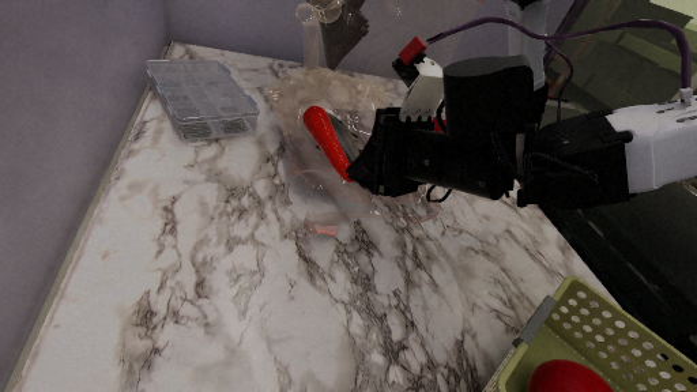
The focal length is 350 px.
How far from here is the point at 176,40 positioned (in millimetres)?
838

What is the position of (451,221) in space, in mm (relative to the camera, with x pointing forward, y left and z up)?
(564, -168, -41)

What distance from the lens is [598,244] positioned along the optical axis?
616 mm

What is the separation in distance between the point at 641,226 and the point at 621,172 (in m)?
0.58

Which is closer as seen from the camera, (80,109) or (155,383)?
(155,383)

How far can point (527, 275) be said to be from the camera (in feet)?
1.68

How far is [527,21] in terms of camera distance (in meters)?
0.62

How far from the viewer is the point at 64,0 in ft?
1.13

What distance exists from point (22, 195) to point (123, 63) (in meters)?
0.31

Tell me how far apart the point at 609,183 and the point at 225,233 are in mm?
401

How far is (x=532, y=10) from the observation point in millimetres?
602

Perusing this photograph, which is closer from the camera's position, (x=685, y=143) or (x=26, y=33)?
(x=685, y=143)

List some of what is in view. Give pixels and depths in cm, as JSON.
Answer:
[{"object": "green plastic basket", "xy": [538, 339], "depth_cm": 42.9}, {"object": "clear plastic case", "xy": [183, 90], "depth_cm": 57.2}, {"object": "orange red fake food", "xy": [313, 123], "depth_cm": 52.3}]

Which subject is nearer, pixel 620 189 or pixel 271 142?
pixel 620 189

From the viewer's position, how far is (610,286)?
1.809 feet

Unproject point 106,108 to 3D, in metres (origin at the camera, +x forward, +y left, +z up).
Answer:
(0.469, 0.327, 0.119)

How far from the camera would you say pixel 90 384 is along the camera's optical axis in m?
0.29
